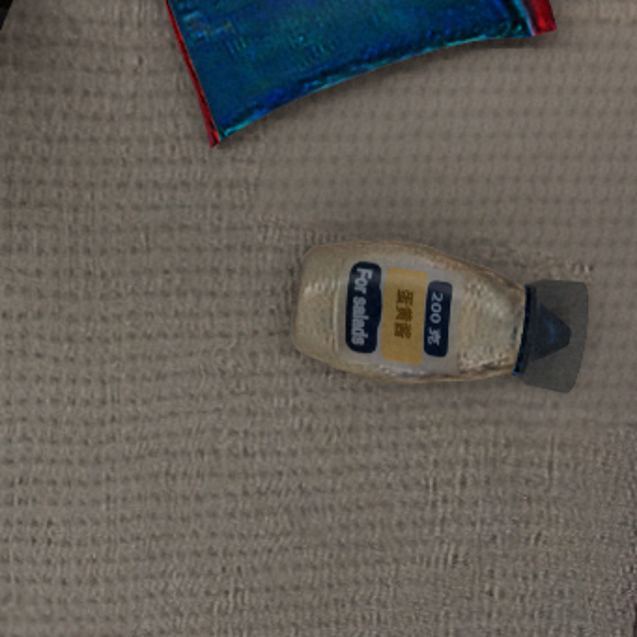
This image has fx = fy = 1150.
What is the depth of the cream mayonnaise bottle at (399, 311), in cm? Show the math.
Actual size ≈ 11.6 cm
Edge pixels: (295, 297), (528, 330)
Size in the image = √((528 − 295)² + (330 − 297)²) = 235 px
Depth = focal length × actual size ÷ size in the image = 1150 × 11.6 ÷ 235 = 56.8 cm
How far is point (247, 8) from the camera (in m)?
0.533
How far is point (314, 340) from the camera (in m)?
0.571
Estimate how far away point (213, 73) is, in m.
0.545
